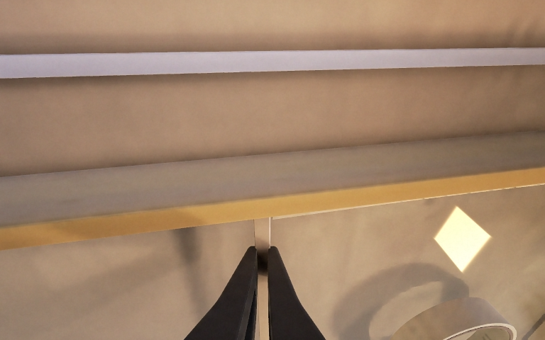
Q1. The point at x=514, y=90 is it farther from camera than the point at x=158, y=29? Yes or no?
A1. Yes

Q2. Can you estimate how far the point at x=158, y=29 is from the thin white strip at x=177, y=62? Answer in a sentence.
A2. As the crow flies, the thin white strip at x=177, y=62 to the point at x=158, y=29 is 1.1cm.

Q3. How far does the thin white strip at x=177, y=62 lie from the point of view of this shot? Answer in a sentence.
A3. The camera is separated from the thin white strip at x=177, y=62 by 7.4cm.

Q4. The point at x=367, y=172 is how far from the camera? Answer in a sentence.
A4. The distance from the camera to the point at x=367, y=172 comes out to 8.3cm.

Q5. How far from the camera would you say the point at x=502, y=42 is? Answer in a sentence.
A5. The distance from the camera to the point at x=502, y=42 comes out to 9.4cm.

Q6. How far does the camera sit from the point at x=373, y=80? Answer in a sentence.
A6. The range from the camera to the point at x=373, y=80 is 9.2cm.

Q7. Guess how far the point at x=307, y=4 is from the lens. Answer in a sentence.
A7. The distance from the camera to the point at x=307, y=4 is 7.7cm.

